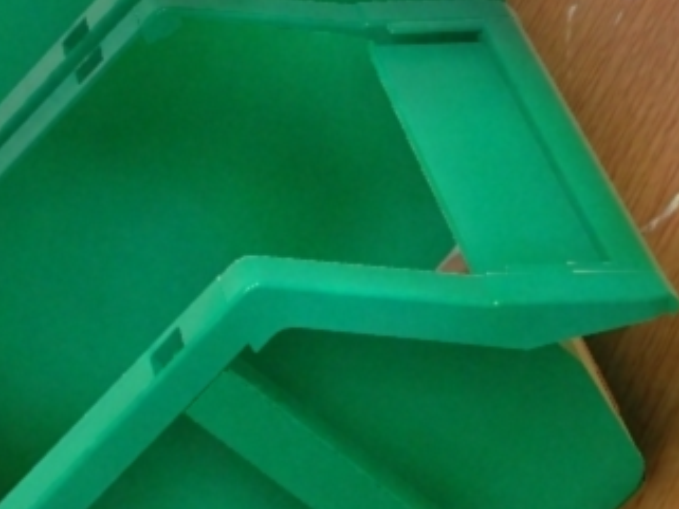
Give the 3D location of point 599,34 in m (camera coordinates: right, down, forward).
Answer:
(0.049, -0.041, 0.675)

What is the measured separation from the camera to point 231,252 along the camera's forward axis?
648mm

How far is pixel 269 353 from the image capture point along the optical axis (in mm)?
545

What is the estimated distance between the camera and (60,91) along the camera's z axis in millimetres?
638

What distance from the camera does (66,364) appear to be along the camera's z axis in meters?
0.653

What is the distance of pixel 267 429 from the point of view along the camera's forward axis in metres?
0.541

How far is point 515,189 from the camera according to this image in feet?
1.903

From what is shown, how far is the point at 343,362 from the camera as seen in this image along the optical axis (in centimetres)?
54.9

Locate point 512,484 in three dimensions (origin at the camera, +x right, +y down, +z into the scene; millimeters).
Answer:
(27, 36, 566)

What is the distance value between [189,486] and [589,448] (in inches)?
2.51

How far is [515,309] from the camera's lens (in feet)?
1.762

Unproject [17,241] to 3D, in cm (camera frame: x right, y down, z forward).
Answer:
(-5.8, -0.2, 64.1)

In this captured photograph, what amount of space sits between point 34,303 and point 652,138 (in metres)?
0.115

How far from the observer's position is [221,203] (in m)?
0.644

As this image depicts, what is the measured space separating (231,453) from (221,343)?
2.6 centimetres
